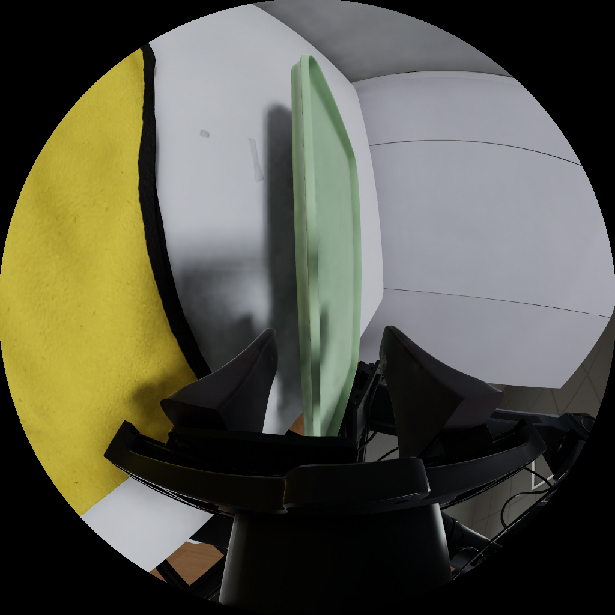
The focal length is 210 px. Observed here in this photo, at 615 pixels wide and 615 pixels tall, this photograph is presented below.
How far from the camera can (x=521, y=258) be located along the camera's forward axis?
0.329m

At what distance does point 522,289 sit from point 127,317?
0.706m

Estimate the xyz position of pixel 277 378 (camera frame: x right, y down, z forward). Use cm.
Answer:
(-3.0, 7.1, 20.4)

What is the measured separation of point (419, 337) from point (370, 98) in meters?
0.724

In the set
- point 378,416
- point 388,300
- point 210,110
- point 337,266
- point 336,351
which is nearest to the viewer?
point 210,110

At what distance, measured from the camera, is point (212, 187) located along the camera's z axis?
0.392 feet

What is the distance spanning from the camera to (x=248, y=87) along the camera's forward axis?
11.4 cm

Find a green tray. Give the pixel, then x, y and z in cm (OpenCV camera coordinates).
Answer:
(329,217), at (1.9, -8.0, 17.6)

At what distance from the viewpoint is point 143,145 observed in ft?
0.211

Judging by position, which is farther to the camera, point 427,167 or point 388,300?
point 388,300

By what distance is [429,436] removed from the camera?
0.183 feet

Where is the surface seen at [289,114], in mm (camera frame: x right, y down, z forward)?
(-20, -213, 166)

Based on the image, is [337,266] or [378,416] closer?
[337,266]

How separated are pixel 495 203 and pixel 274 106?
50.7 cm

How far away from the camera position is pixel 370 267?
435 mm

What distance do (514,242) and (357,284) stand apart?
43.7cm

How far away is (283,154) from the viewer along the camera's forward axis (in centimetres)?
17.2

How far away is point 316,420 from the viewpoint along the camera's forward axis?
0.128 m
